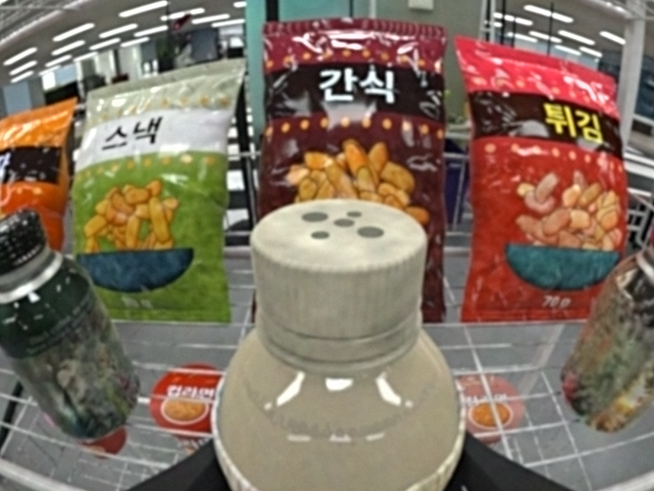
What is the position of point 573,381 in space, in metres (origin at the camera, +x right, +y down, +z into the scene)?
(0.144, 0.075, 0.162)

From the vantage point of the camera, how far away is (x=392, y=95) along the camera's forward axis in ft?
0.724

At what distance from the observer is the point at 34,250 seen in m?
0.123

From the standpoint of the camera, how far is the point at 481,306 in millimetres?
245

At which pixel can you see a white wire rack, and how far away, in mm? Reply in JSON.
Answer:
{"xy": [623, 100], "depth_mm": 236}

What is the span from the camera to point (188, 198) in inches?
9.12

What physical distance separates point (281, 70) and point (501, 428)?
273 mm

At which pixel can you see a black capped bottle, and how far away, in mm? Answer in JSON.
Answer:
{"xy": [66, 364], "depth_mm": 130}

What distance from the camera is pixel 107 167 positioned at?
0.745 feet

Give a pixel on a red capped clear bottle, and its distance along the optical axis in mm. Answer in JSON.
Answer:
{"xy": [627, 318], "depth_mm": 126}

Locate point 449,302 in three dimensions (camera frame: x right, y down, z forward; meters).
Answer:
(0.431, 0.195, 1.186)

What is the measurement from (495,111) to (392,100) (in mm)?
77

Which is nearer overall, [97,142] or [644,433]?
[97,142]

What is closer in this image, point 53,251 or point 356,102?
point 53,251

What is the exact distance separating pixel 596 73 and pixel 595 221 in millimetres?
152

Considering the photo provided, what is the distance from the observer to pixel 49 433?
0.695 metres

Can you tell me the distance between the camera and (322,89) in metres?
0.222

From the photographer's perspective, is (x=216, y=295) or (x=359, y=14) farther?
(x=359, y=14)

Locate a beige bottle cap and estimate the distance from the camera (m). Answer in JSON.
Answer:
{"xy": [315, 307], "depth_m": 0.049}

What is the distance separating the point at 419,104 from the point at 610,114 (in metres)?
0.170

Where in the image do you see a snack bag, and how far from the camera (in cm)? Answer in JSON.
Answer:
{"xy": [555, 263], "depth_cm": 21.8}

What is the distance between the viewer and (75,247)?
24.5cm
